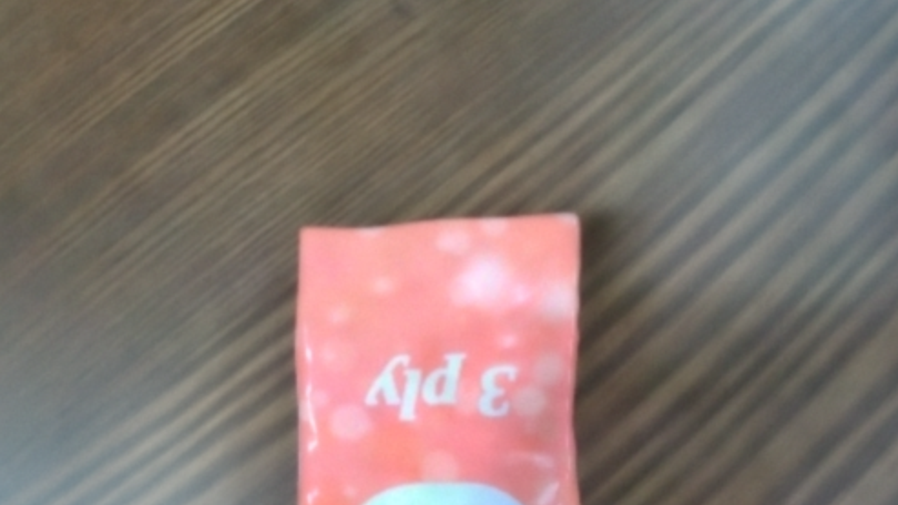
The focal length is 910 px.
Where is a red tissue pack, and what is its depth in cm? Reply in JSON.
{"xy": [458, 494], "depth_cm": 16.4}
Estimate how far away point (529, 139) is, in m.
0.21
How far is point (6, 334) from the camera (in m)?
0.20
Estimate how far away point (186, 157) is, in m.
0.21
